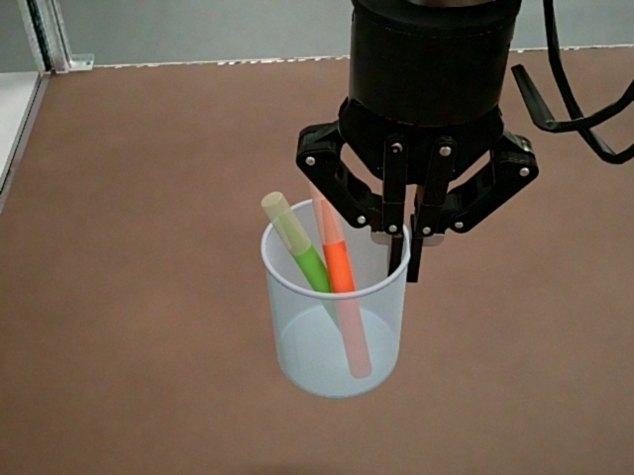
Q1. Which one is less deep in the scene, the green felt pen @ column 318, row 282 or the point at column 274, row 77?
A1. The green felt pen @ column 318, row 282

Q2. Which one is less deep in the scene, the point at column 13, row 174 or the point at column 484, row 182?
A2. The point at column 484, row 182

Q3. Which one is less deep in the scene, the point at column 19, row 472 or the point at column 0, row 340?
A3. The point at column 19, row 472

